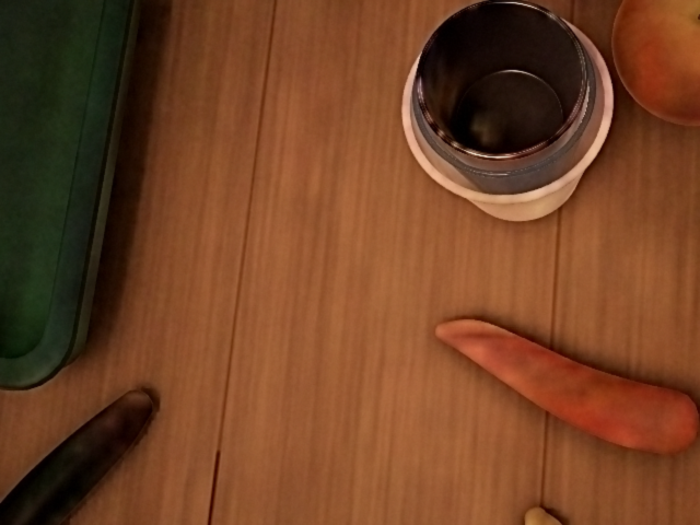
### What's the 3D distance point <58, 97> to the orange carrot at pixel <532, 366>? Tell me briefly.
roughly 294 millimeters

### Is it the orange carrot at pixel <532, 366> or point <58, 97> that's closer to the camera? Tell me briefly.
The orange carrot at pixel <532, 366> is nearer.

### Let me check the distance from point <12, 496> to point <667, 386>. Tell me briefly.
roughly 316 millimeters

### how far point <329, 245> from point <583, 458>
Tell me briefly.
Somewhere around 163 millimeters.

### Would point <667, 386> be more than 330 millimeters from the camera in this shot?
Yes

